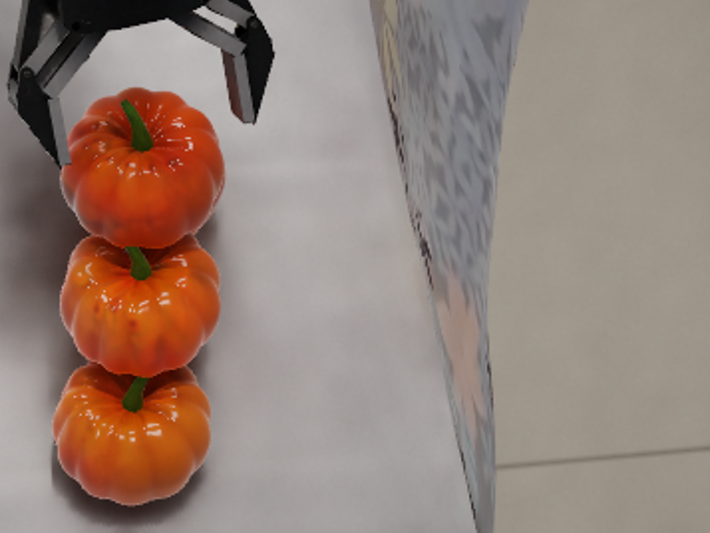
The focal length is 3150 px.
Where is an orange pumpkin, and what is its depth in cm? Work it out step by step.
Position in the image: (130, 148)
Edges: (128, 246), (158, 91)
Span in the image = √((158 - 128)² + (246 - 91)²) = 158 px
Real span ≈ 8.4 cm
Distance from the camera = focal length × real span / span in the image = 3150 × 8.4 / 158 = 167.5 cm
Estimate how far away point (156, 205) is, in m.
1.64
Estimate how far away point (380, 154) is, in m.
1.88
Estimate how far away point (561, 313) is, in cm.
271.4
